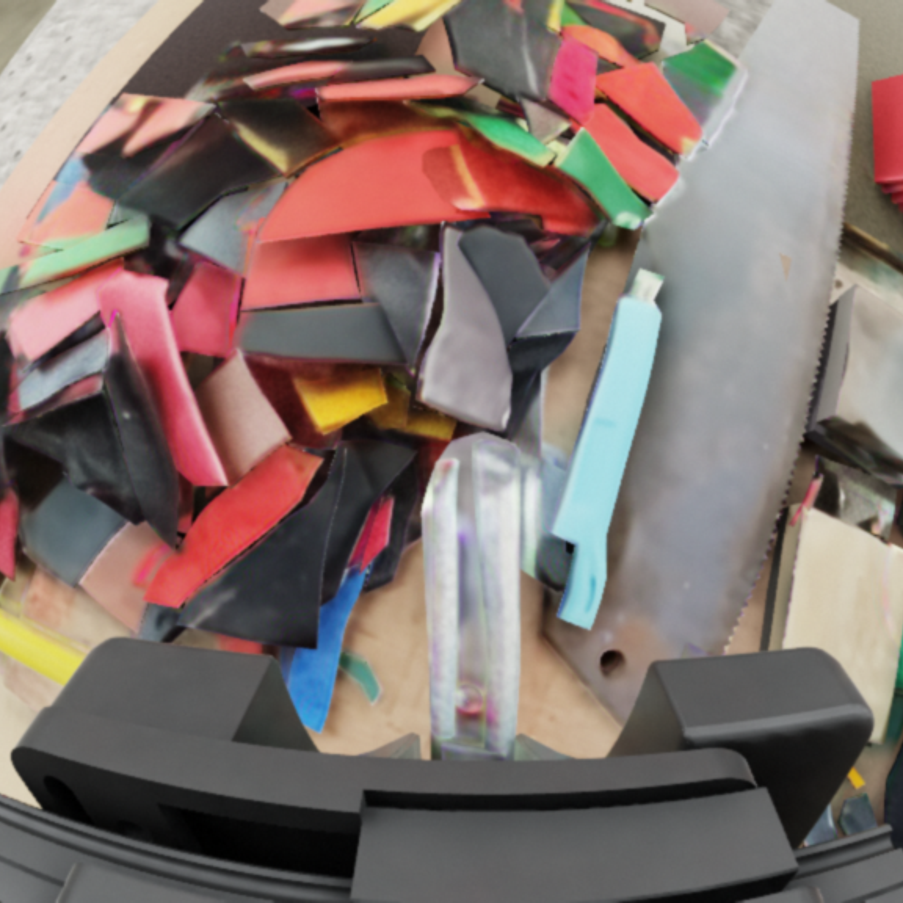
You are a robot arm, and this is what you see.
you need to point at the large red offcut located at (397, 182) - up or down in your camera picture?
up
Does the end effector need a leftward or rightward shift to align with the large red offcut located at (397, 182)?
left
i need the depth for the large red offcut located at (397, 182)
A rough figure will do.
0.20 m
